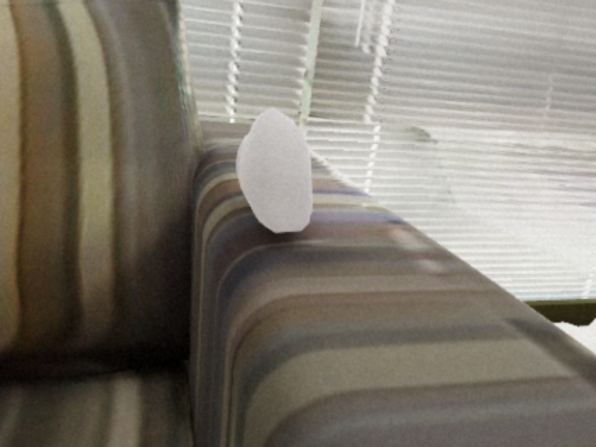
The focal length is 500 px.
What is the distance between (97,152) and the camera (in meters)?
0.444

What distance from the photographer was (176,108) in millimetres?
492

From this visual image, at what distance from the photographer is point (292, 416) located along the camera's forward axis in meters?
0.164

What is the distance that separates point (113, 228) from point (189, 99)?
0.505 ft

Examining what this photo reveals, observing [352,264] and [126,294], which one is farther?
[126,294]

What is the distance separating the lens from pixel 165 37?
1.643 feet

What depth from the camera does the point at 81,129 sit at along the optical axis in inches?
17.51

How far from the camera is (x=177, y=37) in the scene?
1.664 ft

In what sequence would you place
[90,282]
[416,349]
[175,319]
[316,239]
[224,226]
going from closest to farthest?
1. [416,349]
2. [316,239]
3. [224,226]
4. [90,282]
5. [175,319]

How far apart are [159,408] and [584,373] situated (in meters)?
0.334

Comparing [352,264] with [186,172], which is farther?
[186,172]

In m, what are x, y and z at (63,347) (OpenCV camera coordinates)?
(-0.200, 0.105, 0.423)

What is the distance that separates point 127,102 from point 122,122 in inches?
0.83

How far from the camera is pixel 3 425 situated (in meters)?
0.373

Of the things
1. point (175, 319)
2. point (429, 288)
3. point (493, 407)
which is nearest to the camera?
point (493, 407)

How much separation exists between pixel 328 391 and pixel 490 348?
3.01 inches

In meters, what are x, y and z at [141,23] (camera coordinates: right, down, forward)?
(-0.155, -0.198, 0.494)

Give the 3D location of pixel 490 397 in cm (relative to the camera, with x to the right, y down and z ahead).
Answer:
(6.5, 5.9, 17.3)

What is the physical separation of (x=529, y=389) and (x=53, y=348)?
378 millimetres

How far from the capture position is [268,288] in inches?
9.35

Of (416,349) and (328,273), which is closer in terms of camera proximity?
(416,349)

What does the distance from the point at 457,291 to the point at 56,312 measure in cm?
33.0

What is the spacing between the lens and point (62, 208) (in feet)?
1.391
